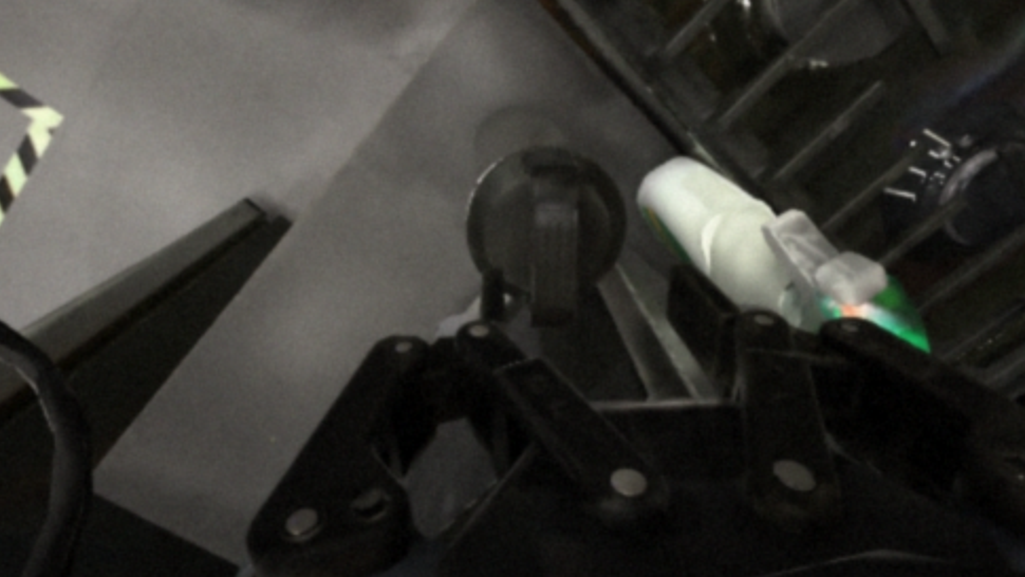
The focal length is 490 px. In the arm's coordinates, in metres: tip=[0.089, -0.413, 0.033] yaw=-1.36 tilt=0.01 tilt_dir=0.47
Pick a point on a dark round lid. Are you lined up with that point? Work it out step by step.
Dark round lid: at (565, 208)
Going straight down, the gripper lands at: (575, 264)
Error right in the picture ≈ -0.004 m
Error up in the picture ≈ 0.022 m
Picture right, in the arm's axes = (cos(yaw), sin(yaw)) = (cos(-1.36), sin(-1.36)) = (0.209, -0.978)
Picture up, in the arm's axes = (-sin(yaw), cos(yaw)) = (0.978, 0.209)
Move = error right × picture right + error up × picture up = -0.004 × (0.209, -0.978) + 0.022 × (0.978, 0.209) = (0.021, 0.009) m
New position = tip + move = (0.089, -0.413) + (0.021, 0.009) = (0.110, -0.404) m
Distance to move = √(0.021² + 0.009²) = 0.023 m
Lined up (within 0.02 m)? 0.023 ≥ 0.02, so no
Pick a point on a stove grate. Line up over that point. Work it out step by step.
Stove grate: at (685, 96)
Going straight down, the gripper lands at: (575, 264)
Error right in the picture ≈ 0.102 m
Error up in the picture ≈ 0.048 m
Picture right, in the arm's axes = (cos(yaw), sin(yaw)) = (cos(-1.36), sin(-1.36)) = (0.209, -0.978)
Picture up, in the arm's axes = (-sin(yaw), cos(yaw)) = (0.978, 0.209)
Move = error right × picture right + error up × picture up = 0.102 × (0.209, -0.978) + 0.048 × (0.978, 0.209) = (0.068, -0.090) m
New position = tip + move = (0.089, -0.413) + (0.068, -0.090) = (0.157, -0.503) m
Distance to move = √(0.068² + (-0.090)²) = 0.113 m
Lined up before moving (within 0.02 m)? 0.113 ≥ 0.02, so no
